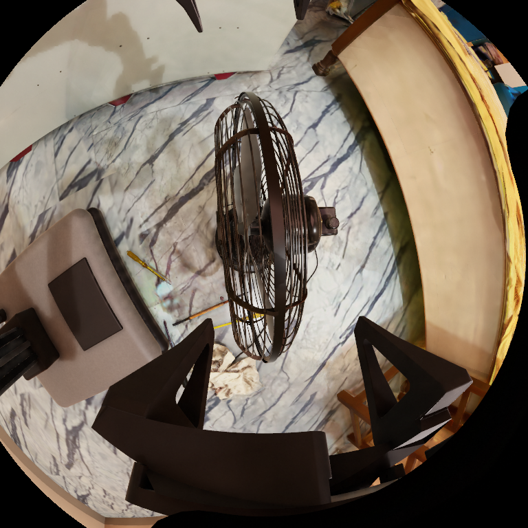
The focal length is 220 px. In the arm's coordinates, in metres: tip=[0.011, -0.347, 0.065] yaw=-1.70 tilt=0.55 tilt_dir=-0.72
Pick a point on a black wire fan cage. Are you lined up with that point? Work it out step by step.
Black wire fan cage: pixel (237, 301)
Where the gripper would land: (252, 299)
Gap right in the picture ≈ -0.011 m
Gap up in the picture ≈ -0.004 m
Picture right, in the arm's axes = (cos(yaw), sin(yaw)) = (cos(-1.70), sin(-1.70)) = (-0.129, -0.992)
Picture up, in the arm's axes = (-sin(yaw), cos(yaw)) = (0.992, -0.129)
Move = gap right × picture right + gap up × picture up = -0.011 × (-0.129, -0.992) + (-0.004) × (0.992, -0.129) = (-0.003, 0.011) m
New position = tip + move = (0.011, -0.347) + (-0.003, 0.011) = (0.008, -0.336) m
Length of the move = √((-0.003)² + 0.011²) = 0.011 m
Lined up (within 0.02 m)? 0.011 < 0.02, so yes
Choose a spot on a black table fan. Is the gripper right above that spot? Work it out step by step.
Black table fan: pixel (301, 224)
Where the gripper would land: (252, 299)
Gap right in the picture ≈ 0.035 m
Gap up in the picture ≈ 0.067 m
Picture right, in the arm's axes = (cos(yaw), sin(yaw)) = (cos(-1.70), sin(-1.70)) = (-0.129, -0.992)
Picture up, in the arm's axes = (-sin(yaw), cos(yaw)) = (0.992, -0.129)
Move = gap right × picture right + gap up × picture up = 0.035 × (-0.129, -0.992) + 0.067 × (0.992, -0.129) = (0.062, -0.043) m
New position = tip + move = (0.011, -0.347) + (0.062, -0.043) = (0.073, -0.390) m
Length of the move = √(0.062² + (-0.043)²) = 0.075 m
Lined up (within 0.02 m)? 0.075 ≥ 0.02, so no
